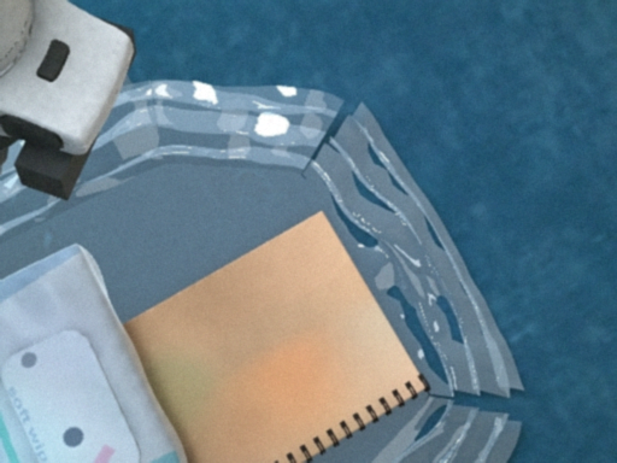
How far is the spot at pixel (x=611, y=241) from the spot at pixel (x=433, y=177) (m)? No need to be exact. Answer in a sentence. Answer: The actual distance between the spot at pixel (x=611, y=241) and the spot at pixel (x=433, y=177) is close to 0.14 m.
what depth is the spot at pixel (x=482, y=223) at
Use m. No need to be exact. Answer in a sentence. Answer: Looking through the camera, the spot at pixel (x=482, y=223) is about 1.06 m away.
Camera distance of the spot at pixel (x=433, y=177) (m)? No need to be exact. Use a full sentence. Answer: The distance between the camera and the spot at pixel (x=433, y=177) comes out to 1.06 m.
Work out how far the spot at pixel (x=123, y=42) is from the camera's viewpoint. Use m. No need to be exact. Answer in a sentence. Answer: The range from the camera to the spot at pixel (x=123, y=42) is 0.71 m.
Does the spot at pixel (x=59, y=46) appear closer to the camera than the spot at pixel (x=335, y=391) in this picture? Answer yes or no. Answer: yes
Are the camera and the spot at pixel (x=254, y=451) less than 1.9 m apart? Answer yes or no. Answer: yes
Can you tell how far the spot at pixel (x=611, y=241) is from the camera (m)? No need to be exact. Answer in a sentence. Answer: From the lens, the spot at pixel (x=611, y=241) is about 1.07 m away.
